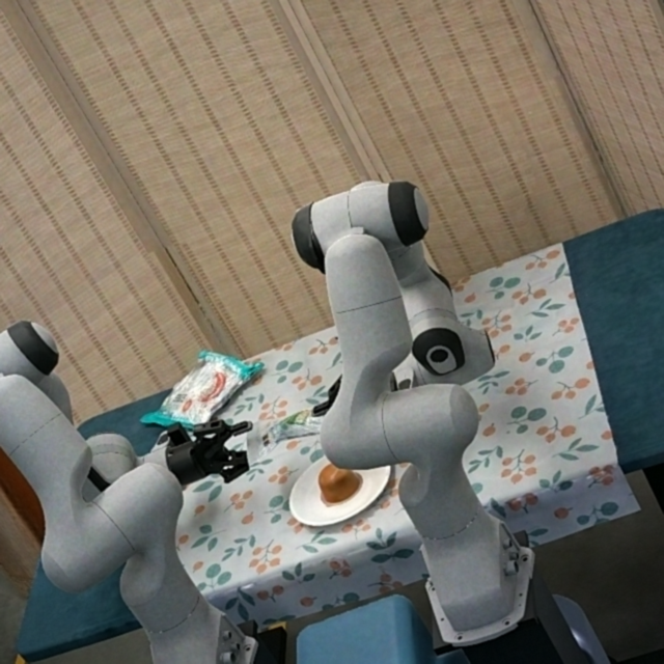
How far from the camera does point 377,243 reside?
261.3 cm

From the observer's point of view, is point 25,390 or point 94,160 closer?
point 25,390

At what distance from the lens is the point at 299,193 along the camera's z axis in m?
3.915

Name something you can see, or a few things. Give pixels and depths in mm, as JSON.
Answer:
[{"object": "amber jelly", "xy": [337, 482], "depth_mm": 3119}]

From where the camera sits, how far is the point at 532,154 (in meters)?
3.761

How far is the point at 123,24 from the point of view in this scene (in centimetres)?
370.4

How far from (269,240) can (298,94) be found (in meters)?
0.392

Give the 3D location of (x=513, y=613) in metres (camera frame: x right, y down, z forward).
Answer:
(0.283, 0.441, 2.707)

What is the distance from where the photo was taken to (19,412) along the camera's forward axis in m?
2.735

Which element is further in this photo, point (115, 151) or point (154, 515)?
point (115, 151)

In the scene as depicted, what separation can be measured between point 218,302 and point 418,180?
0.600 meters

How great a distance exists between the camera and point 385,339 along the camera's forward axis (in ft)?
8.497

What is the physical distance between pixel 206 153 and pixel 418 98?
50.2 cm

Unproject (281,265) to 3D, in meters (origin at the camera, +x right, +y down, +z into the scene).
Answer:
(-0.118, -0.156, 4.039)

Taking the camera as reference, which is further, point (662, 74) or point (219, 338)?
point (219, 338)

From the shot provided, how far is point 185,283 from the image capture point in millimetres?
4092

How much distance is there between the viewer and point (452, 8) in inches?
140.81

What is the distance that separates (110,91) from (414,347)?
1164mm
